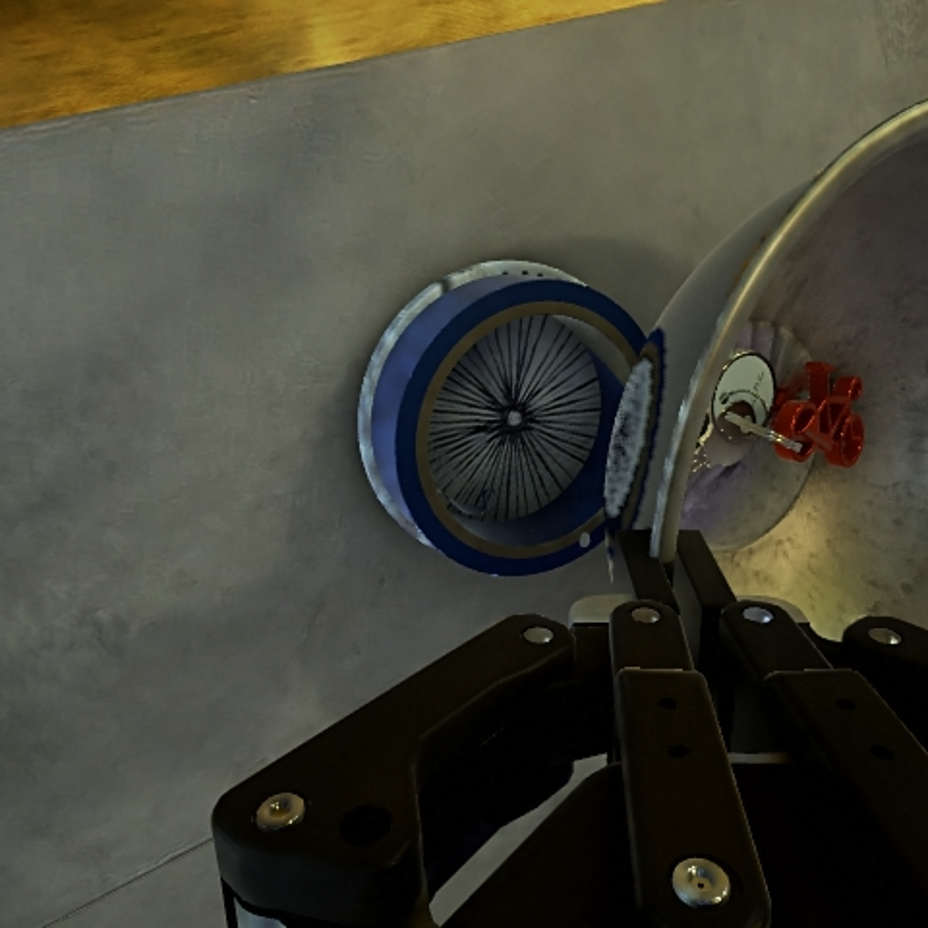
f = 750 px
**Tell me the horizontal and vertical moves to align the end effector with the keys. Measure in mm. Just the number. Count right and down as positive.**
[44, -24]

**Determine the axial distance between the fingertips and the keys. Measure in mm. Just the number.**
93

